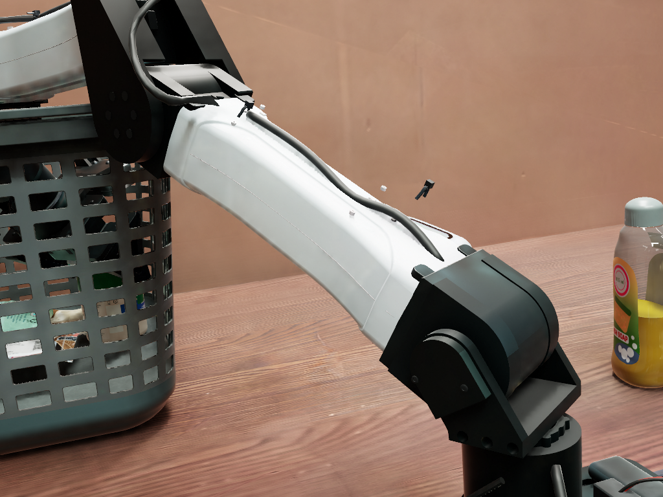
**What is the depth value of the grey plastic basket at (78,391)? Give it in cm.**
64.8 cm

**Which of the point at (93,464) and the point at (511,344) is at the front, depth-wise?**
the point at (511,344)

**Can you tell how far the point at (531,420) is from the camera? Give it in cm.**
35.5 cm

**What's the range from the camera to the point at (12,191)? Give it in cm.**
51.9 cm

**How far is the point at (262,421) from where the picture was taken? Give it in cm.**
61.9 cm

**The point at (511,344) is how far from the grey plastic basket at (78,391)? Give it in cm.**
44.8 cm

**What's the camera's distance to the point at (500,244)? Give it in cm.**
124.2 cm

